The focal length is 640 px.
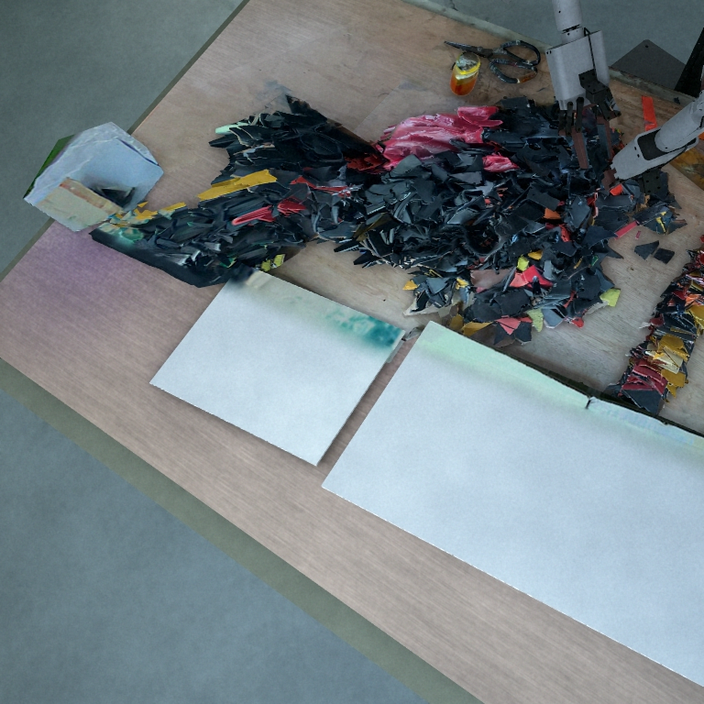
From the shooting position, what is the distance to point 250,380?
1194 mm

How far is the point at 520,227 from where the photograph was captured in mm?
1200

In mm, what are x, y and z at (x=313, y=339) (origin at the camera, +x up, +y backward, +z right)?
(24, -1210, -74)

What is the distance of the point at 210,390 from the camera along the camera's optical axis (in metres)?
1.196

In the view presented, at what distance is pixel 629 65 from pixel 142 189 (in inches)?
55.01

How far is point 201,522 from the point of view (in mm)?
1149

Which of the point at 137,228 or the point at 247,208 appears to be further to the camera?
the point at 137,228

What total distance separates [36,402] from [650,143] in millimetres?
1187

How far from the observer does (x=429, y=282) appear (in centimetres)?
122.1

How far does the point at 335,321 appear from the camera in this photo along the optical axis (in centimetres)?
121.8

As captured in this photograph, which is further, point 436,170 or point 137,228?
point 137,228

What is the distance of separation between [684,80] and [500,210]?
82.0 cm

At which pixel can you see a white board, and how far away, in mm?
[266,342], 1219 mm

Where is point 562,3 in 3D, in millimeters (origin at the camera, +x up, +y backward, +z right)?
(540, -983, 325)

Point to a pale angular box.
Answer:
(111,174)

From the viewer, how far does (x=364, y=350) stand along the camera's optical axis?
1190mm

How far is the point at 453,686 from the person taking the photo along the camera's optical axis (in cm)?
100.9

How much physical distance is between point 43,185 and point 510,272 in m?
1.054

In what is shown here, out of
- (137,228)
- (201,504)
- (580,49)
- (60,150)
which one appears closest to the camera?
(580,49)
